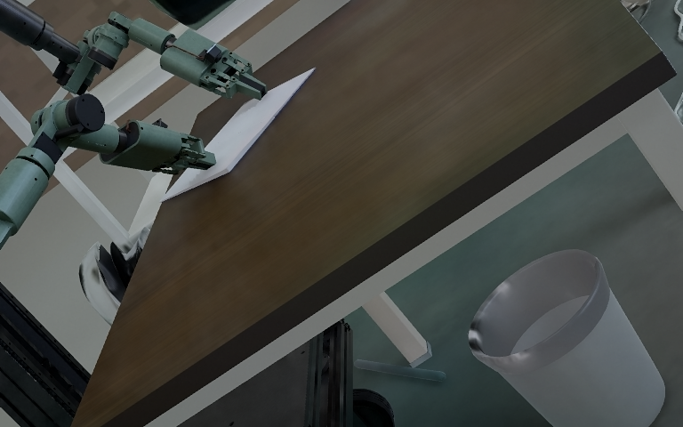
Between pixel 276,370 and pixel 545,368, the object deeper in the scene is pixel 276,370.
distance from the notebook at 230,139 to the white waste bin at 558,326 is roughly 0.68 meters
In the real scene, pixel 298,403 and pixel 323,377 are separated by 0.33 meters, point to point.
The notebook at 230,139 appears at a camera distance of 2.05 meters.
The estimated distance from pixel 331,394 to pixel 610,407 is 0.54 meters.
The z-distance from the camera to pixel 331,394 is 2.18 meters.
